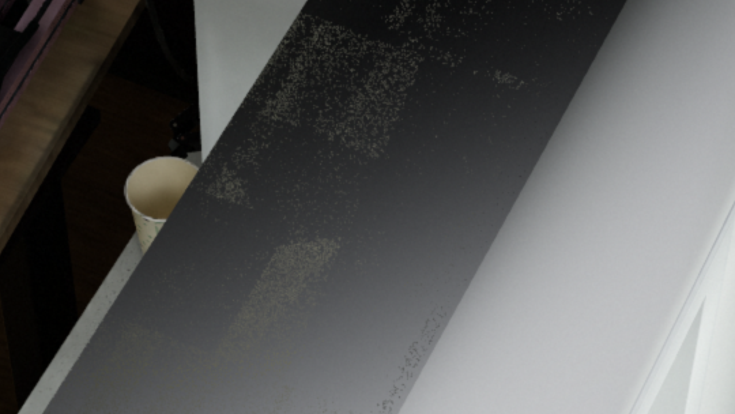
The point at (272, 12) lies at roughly 2.3 m from the camera.
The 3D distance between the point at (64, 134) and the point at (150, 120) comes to 1.0 m.
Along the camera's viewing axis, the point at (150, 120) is 4.6 m out.
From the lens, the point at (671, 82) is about 1.5 m away.
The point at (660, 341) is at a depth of 1.8 m.
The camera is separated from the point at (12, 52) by 3.6 m.
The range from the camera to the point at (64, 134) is 3.6 m.
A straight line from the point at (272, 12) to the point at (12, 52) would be 1.3 m long.
